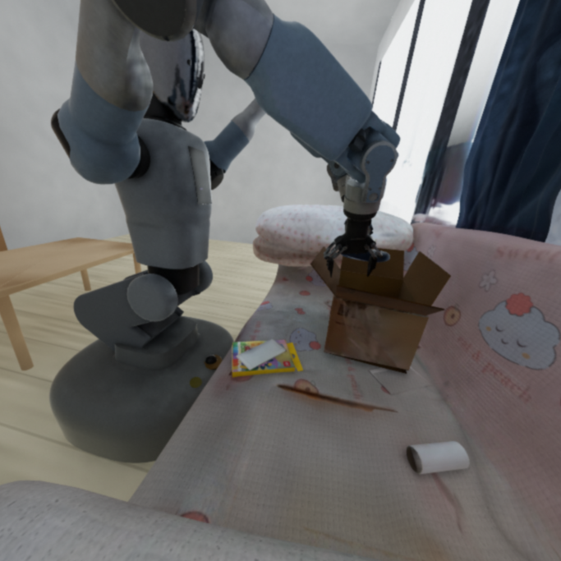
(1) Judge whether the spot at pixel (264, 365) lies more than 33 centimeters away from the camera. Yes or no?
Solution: Yes.
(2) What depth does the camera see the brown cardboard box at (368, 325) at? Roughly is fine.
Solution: 65 centimeters.
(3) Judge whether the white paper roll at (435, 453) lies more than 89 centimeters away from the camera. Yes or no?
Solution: No.
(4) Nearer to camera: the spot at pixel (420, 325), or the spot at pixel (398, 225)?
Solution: The spot at pixel (420, 325).
